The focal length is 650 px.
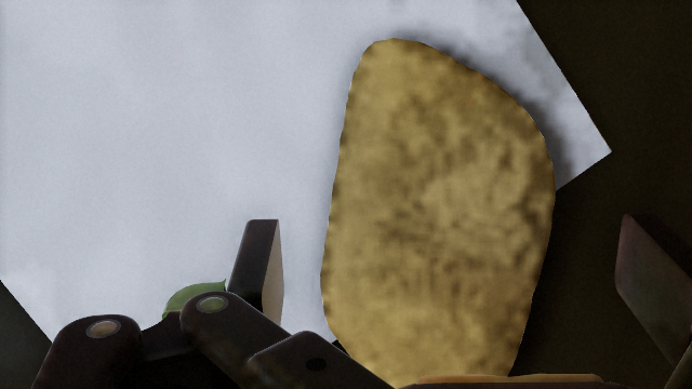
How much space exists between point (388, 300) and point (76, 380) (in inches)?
4.00

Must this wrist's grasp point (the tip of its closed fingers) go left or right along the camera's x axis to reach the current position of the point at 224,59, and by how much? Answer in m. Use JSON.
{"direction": "left", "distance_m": 0.059}

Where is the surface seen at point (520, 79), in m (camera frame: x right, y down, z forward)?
(0.047, -0.031, 0.176)

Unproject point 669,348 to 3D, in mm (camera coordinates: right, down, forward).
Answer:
(68, 32, 137)

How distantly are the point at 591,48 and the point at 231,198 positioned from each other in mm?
107

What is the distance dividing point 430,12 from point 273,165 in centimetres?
6.0

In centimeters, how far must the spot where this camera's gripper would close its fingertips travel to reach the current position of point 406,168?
1.9

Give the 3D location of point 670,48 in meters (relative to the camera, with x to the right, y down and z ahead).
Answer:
(0.088, -0.040, 0.176)

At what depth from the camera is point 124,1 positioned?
0.170 m

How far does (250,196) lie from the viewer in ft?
0.603

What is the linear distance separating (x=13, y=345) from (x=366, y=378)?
0.150 meters

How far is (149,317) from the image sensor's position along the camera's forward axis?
0.192 meters

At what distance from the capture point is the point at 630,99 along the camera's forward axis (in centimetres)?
17.9

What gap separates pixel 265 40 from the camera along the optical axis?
17.3 cm

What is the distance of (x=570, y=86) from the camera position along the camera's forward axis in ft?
0.578

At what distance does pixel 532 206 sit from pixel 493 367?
0.050 m

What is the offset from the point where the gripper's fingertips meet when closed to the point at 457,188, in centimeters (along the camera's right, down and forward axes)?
(0.5, -1.1, 0.2)

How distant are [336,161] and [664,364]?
4.71 inches

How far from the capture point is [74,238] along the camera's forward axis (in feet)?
0.610

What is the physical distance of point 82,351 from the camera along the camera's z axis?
0.106 meters

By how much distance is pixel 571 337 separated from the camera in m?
0.197

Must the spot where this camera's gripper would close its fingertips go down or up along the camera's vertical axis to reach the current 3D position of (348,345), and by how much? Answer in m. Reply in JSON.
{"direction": "down", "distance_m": 0.035}
